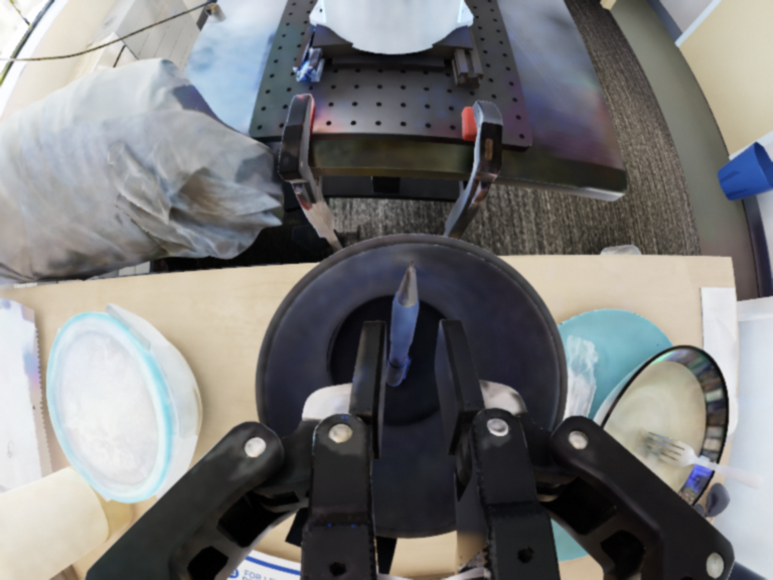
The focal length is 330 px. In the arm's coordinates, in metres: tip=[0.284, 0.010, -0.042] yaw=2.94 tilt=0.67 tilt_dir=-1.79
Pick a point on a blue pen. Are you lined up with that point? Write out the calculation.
Blue pen: at (396, 370)
Spot straight below the gripper: (400, 339)
Error right in the picture ≈ 0.000 m
Error up in the picture ≈ -0.019 m
Picture right, in the arm's axes = (cos(yaw), sin(yaw)) = (cos(2.94), sin(2.94)) = (-0.980, 0.200)
Picture up, in the arm's axes = (-sin(yaw), cos(yaw)) = (-0.200, -0.980)
Move = error right × picture right + error up × picture up = 0.000 × (-0.980, 0.200) + (-0.019) × (-0.200, -0.980) = (0.004, 0.019) m
Target = tip + move = (0.284, 0.010) + (0.004, 0.019) = (0.288, 0.029) m
Distance to move = √(0.004² + 0.019²) = 0.019 m
Lined up (within 0.02 m)? 0.019 < 0.02, so yes
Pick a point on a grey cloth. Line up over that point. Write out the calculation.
Grey cloth: at (133, 161)
Spot straight below the gripper: (400, 339)
Error right in the picture ≈ -0.214 m
Error up in the picture ≈ 0.135 m
Picture right, in the arm's axes = (cos(yaw), sin(yaw)) = (cos(2.94), sin(2.94)) = (-0.980, 0.200)
Picture up, in the arm's axes = (-sin(yaw), cos(yaw)) = (-0.200, -0.980)
Move = error right × picture right + error up × picture up = -0.214 × (-0.980, 0.200) + 0.135 × (-0.200, -0.980) = (0.183, -0.175) m
Target = tip + move = (0.284, 0.010) + (0.183, -0.175) = (0.467, -0.165) m
Distance to move = √(0.183² + (-0.175)²) = 0.253 m
Lined up to begin with (within 0.02 m)? 0.253 ≥ 0.02, so no
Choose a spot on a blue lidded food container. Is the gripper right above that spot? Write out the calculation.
Blue lidded food container: at (176, 374)
Spot straight below the gripper: (400, 339)
Error right in the picture ≈ -0.171 m
Error up in the picture ≈ -0.034 m
Picture right, in the arm's axes = (cos(yaw), sin(yaw)) = (cos(2.94), sin(2.94)) = (-0.980, 0.200)
Picture up, in the arm's axes = (-sin(yaw), cos(yaw)) = (-0.200, -0.980)
Move = error right × picture right + error up × picture up = -0.171 × (-0.980, 0.200) + (-0.034) × (-0.200, -0.980) = (0.174, -0.001) m
Target = tip + move = (0.284, 0.010) + (0.174, -0.001) = (0.458, 0.009) m
Distance to move = √(0.174² + (-0.001)²) = 0.174 m
Lined up (within 0.02 m)? 0.174 ≥ 0.02, so no
